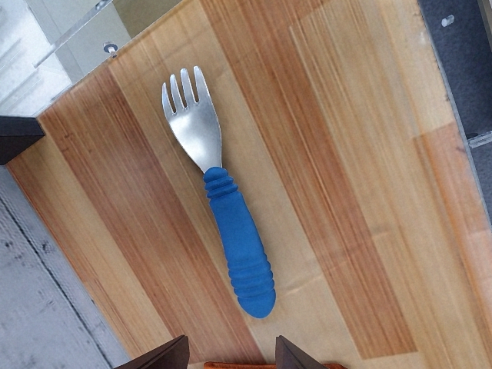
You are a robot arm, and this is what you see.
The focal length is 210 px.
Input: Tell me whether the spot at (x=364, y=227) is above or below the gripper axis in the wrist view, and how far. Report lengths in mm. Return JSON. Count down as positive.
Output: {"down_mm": -37}
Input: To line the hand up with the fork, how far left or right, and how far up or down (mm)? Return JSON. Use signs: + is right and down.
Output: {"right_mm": -7, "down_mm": -55}
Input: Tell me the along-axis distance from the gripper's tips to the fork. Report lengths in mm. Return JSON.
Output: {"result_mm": 38}
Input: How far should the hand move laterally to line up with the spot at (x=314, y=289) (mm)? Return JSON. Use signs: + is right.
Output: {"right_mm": 46}
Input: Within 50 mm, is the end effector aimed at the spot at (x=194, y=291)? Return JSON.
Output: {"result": true}
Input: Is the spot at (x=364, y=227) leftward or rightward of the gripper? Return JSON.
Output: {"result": "right"}
